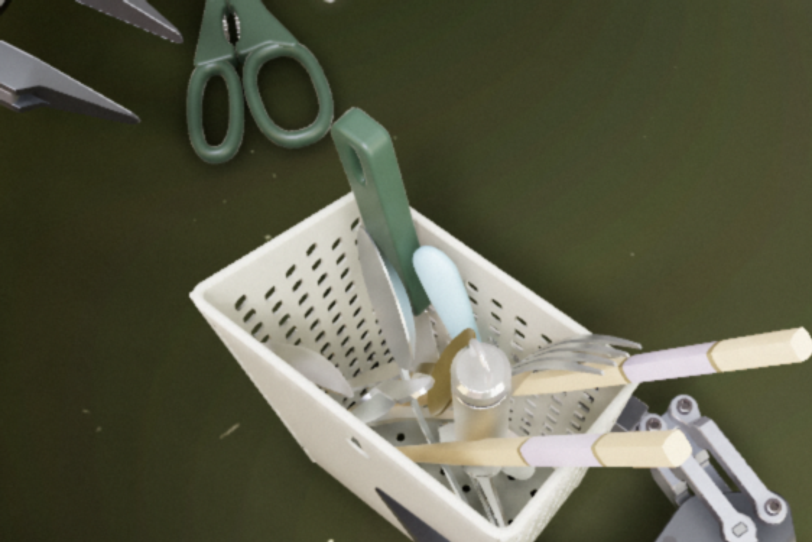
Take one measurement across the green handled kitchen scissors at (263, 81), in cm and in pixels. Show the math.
True size ≈ 6.9 cm
Edges: (189, 81), (327, 81)
Apparent size = 327 − 189 = 138 px
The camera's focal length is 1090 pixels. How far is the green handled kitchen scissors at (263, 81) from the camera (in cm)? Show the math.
Depth = focal length × true size ÷ apparent size = 1090 × 6.9 ÷ 138 = 54.5 cm
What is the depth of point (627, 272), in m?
0.504
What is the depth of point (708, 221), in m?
0.514
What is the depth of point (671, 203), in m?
0.519
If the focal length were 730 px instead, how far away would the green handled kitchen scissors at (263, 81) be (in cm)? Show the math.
Depth = focal length × true size ÷ apparent size = 730 × 6.9 ÷ 138 = 36.5 cm
